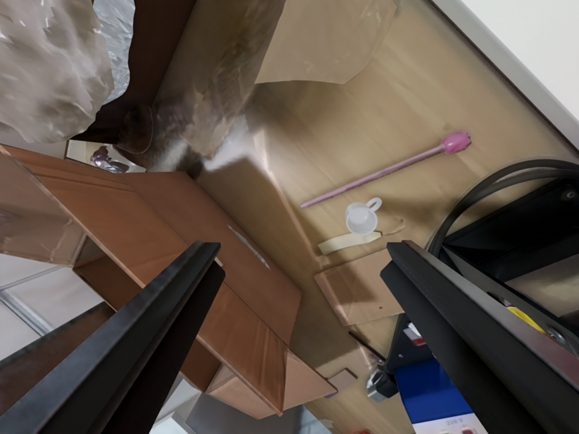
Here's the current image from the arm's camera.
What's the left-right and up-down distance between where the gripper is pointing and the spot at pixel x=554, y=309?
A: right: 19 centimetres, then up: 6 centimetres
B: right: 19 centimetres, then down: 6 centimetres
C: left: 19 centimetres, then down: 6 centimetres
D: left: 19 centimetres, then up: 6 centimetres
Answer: B
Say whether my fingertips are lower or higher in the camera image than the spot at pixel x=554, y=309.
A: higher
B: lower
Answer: A
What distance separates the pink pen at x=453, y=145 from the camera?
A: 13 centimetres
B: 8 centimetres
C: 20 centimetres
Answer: C
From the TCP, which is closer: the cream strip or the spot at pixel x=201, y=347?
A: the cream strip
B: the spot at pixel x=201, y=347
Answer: A
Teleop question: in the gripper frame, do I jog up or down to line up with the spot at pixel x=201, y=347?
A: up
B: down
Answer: B
